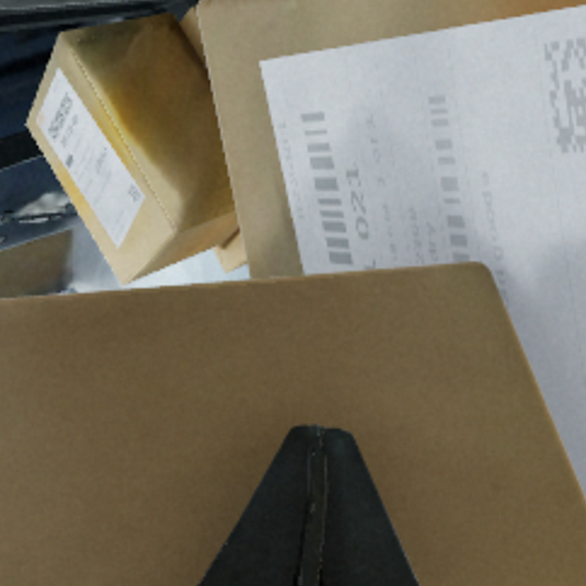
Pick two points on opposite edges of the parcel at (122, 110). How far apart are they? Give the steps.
Actual span ≈ 18.5 cm
Edge pixels: (87, 27), (185, 258)
Span in pixels = √((185 − 87)² + (258 − 27)²) = 251 px
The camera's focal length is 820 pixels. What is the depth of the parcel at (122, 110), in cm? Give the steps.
Distance from the camera = focal length × actual span ÷ span in pixels = 820 × 18.5 ÷ 251 = 60.4 cm
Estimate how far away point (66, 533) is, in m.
0.088
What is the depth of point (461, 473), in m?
0.112
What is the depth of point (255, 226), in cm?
18.3
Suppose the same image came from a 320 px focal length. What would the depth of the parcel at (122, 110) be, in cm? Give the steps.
Distance from the camera = focal length × actual span ÷ span in pixels = 320 × 18.5 ÷ 251 = 23.6 cm
